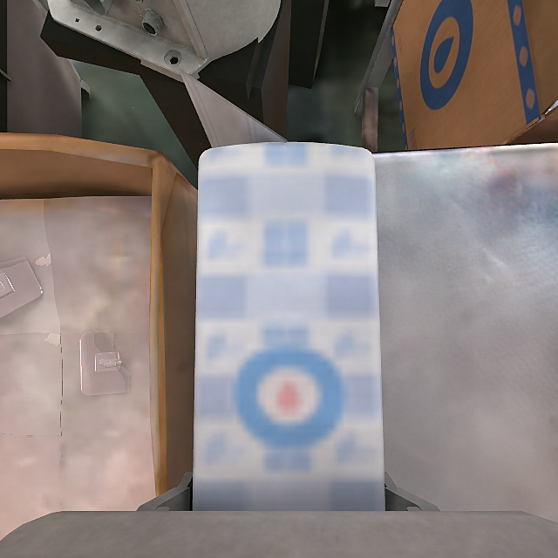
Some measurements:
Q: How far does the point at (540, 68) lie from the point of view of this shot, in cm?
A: 30.6 cm.
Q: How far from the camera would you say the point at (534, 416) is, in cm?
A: Maybe 29.4 cm.
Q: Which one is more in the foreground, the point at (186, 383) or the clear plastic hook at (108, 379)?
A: The point at (186, 383).
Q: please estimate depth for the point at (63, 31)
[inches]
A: I'd say 11.9 in.
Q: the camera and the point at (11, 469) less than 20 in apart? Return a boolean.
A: true
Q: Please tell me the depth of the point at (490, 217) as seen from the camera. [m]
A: 0.310 m from the camera.
